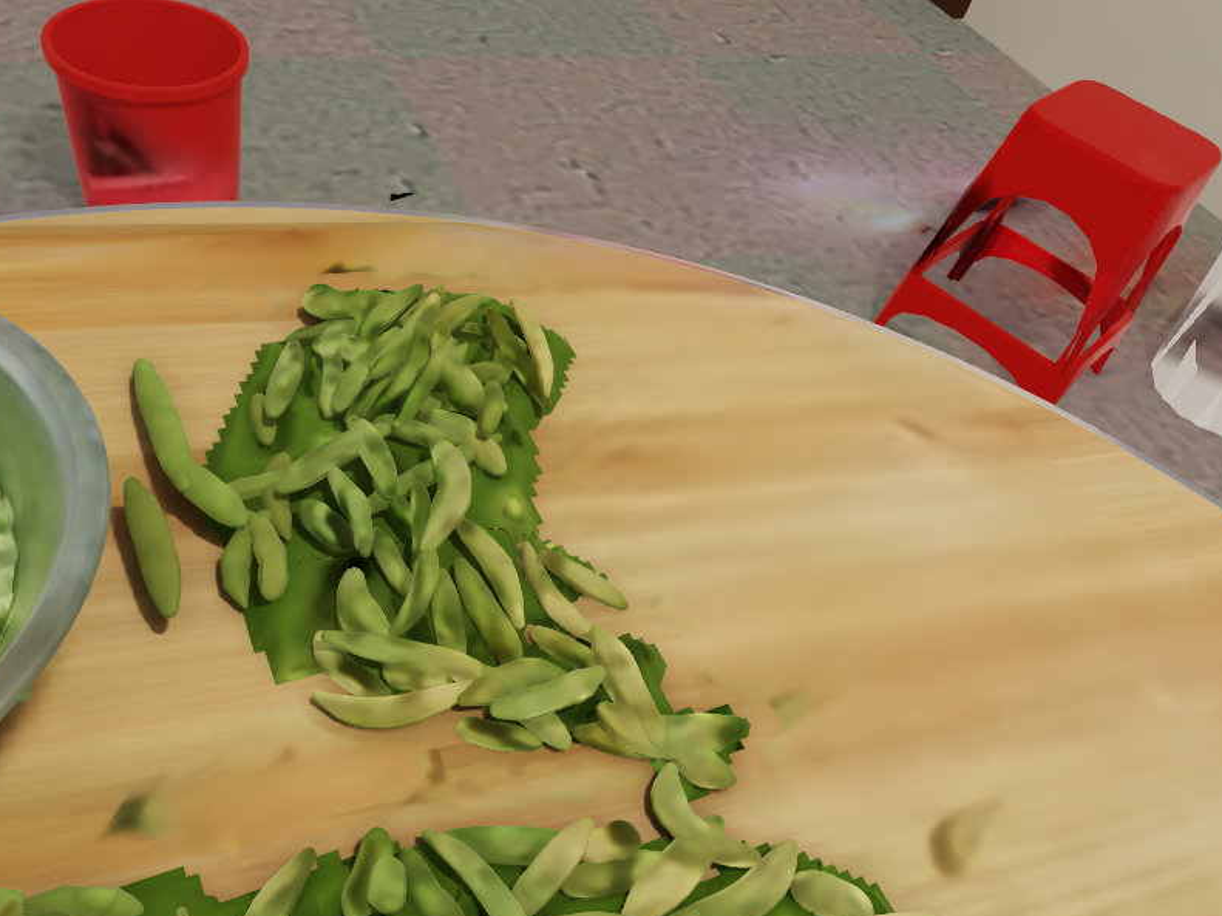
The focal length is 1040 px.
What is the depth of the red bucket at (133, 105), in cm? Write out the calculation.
Physical span ≈ 24.7 cm
Opposite edges: (62, 103), (240, 96)
Apparent span = √((240 − 62)² + (103 − 96)²) = 178 px
Depth = focal length × physical span ÷ apparent span = 1040 × 24.7 ÷ 178 = 144.3 cm
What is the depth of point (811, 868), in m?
0.39
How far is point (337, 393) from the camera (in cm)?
47.5
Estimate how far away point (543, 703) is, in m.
0.39
